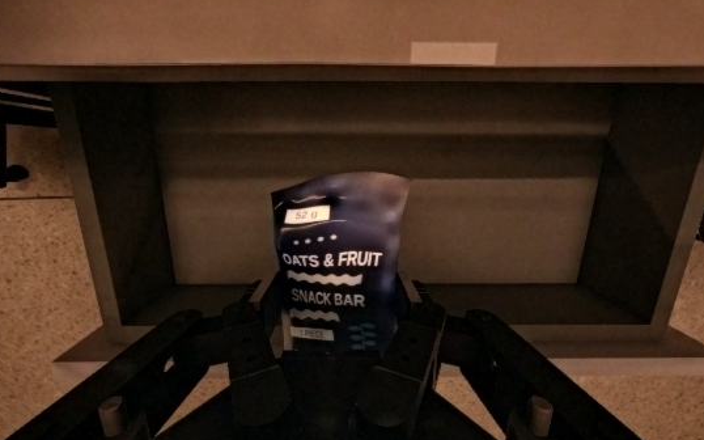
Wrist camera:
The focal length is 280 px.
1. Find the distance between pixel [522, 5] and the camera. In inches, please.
That's 3.5 inches.
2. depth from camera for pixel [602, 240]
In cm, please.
It's roughly 32.9 centimetres from the lens.
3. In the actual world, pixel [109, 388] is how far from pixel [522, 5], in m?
It comes to 0.161 metres.
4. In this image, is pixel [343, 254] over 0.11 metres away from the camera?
yes
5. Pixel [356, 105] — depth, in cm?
The depth is 30.9 centimetres.
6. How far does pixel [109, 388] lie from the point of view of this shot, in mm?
Roughly 72 millimetres.
